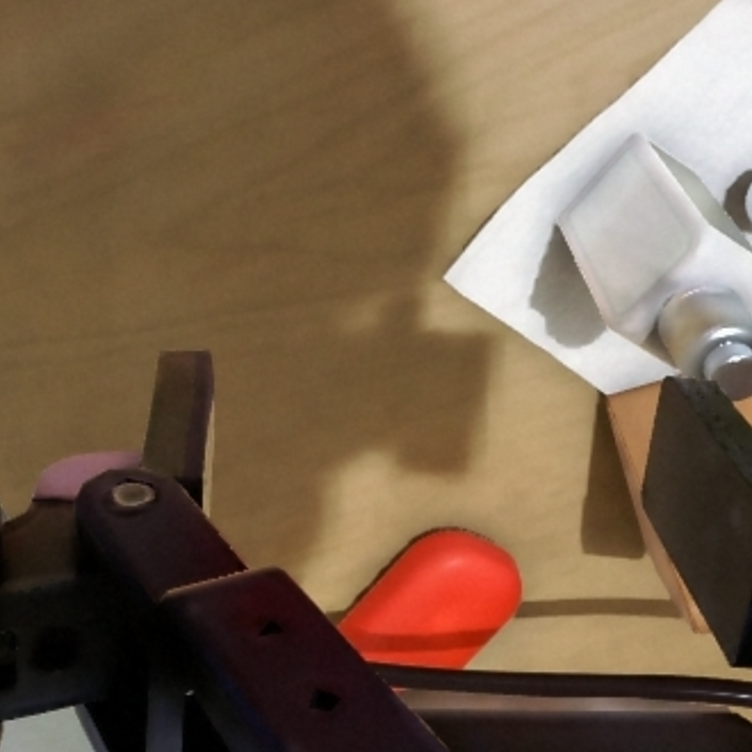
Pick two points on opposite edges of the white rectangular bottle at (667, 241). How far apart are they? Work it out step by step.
Real size ≈ 3.7 cm
Opposite edges: (595, 298), (718, 202)
Size in the image = √((718 − 595)² + (298 − 202)²) = 156 px
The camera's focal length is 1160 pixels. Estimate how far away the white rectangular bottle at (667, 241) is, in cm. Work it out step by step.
Distance = focal length × real size / size in the image = 1160 × 3.7 / 156 = 27.5 cm
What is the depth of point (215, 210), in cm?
30.2
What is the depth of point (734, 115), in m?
0.289
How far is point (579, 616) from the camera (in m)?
0.384
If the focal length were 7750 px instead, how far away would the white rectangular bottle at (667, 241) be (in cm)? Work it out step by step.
Distance = focal length × real size / size in the image = 7750 × 3.7 / 156 = 183.8 cm
